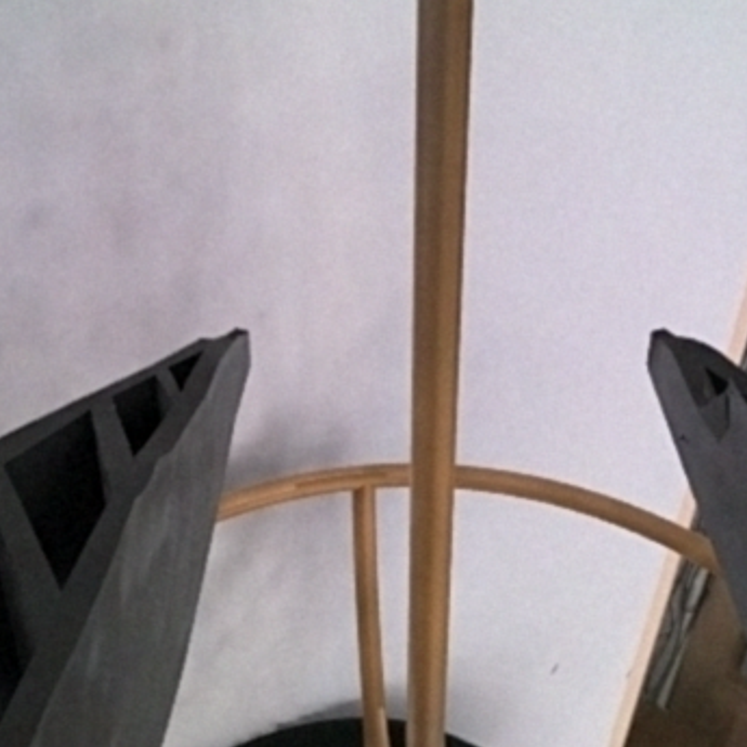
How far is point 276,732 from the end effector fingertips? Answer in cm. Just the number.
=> 18.6
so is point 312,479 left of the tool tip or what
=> yes
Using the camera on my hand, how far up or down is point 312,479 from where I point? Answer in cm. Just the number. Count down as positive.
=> 7.8
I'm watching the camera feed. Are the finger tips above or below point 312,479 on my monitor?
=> above
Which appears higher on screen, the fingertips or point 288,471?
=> the fingertips
